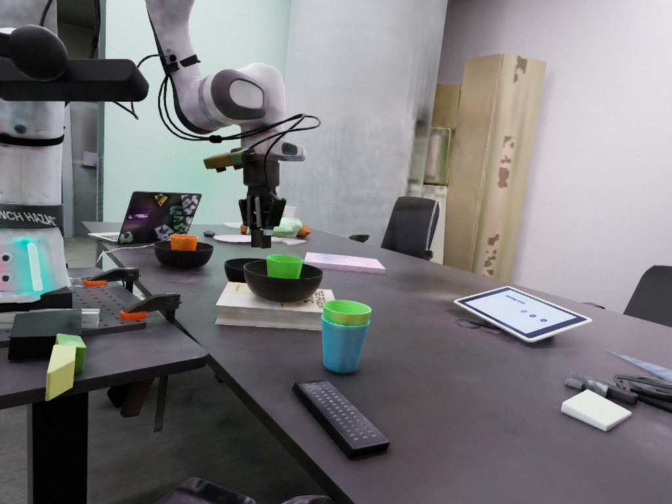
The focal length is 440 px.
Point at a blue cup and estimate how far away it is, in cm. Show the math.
Location: (339, 354)
Edge pixels: (322, 342), (362, 347)
Apparent size = √((362 − 322)² + (347 − 342)²) = 40 px
Real size ≈ 6.4 cm
Distance = focal length × real size / apparent size = 440 × 6.4 / 40 = 70.4 cm
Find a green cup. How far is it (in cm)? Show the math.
Location: (344, 309)
Edge pixels: (323, 310), (369, 315)
Apparent size = √((369 − 323)² + (315 − 310)²) = 46 px
Real size ≈ 7.5 cm
Distance = focal length × real size / apparent size = 440 × 7.5 / 46 = 71.7 cm
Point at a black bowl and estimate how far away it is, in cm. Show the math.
Location: (289, 290)
Edge pixels: (245, 279), (319, 285)
Apparent size = √((319 − 245)² + (285 − 279)²) = 74 px
Real size ≈ 15.3 cm
Distance = focal length × real size / apparent size = 440 × 15.3 / 74 = 91.0 cm
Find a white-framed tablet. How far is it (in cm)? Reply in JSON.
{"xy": [495, 309], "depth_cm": 108.9}
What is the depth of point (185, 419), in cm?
182.2
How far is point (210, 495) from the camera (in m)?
0.479
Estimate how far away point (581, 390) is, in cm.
74.3
